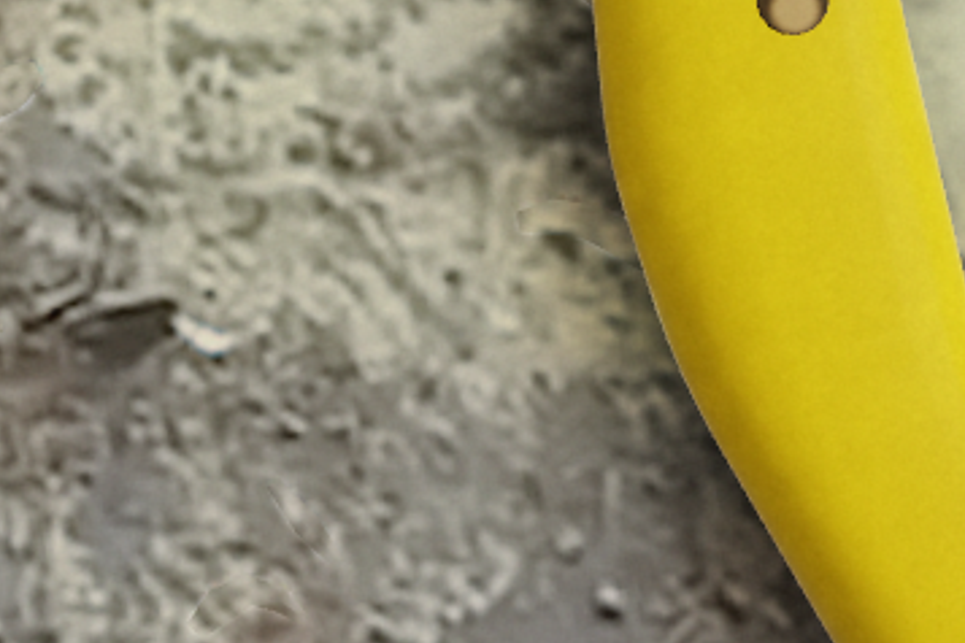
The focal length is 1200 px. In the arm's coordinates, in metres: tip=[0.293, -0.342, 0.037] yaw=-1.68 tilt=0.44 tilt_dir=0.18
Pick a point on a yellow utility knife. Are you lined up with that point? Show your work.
Yellow utility knife: pixel (801, 95)
Where the gripper would land: (403, 371)
Gap right in the image ≈ 0.041 m
Gap up in the image ≈ 0.026 m
Image right, in the arm's axes = (cos(yaw), sin(yaw)) = (cos(-1.68), sin(-1.68)) = (-0.109, -0.994)
Image up, in the arm's axes = (-sin(yaw), cos(yaw)) = (0.994, -0.109)
Move = gap right × image right + gap up × image up = 0.041 × (-0.109, -0.994) + 0.026 × (0.994, -0.109) = (0.021, -0.044) m
New position = tip + move = (0.293, -0.342) + (0.021, -0.044) = (0.314, -0.386) m
Distance to move = √(0.021² + (-0.044)²) = 0.049 m
Lined up (within 0.02 m)? 0.049 ≥ 0.02, so no
